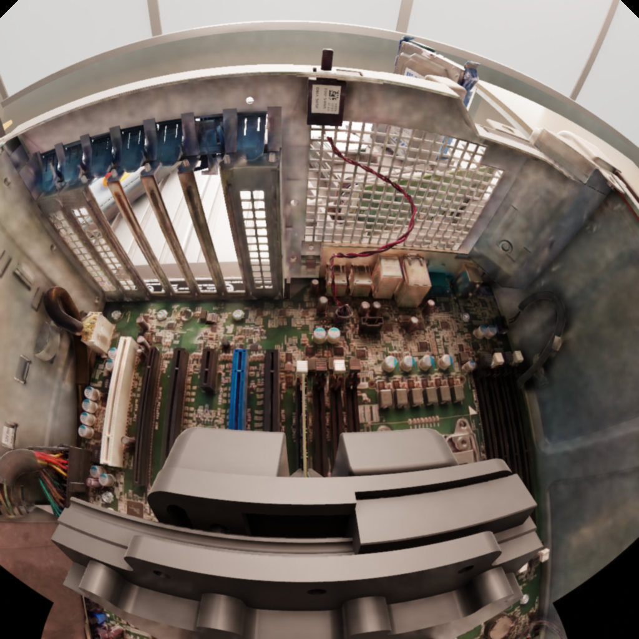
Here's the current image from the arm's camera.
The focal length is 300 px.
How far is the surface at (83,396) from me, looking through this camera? 0.160 m
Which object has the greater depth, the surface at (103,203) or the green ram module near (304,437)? the surface at (103,203)
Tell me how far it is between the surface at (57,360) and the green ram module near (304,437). 0.167 m
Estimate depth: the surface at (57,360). 0.144 m
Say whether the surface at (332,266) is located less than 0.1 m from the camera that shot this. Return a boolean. false
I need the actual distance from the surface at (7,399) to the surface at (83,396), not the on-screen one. 0.064 m
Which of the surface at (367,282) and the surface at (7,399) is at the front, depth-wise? the surface at (7,399)
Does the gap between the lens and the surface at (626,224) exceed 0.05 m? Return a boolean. true
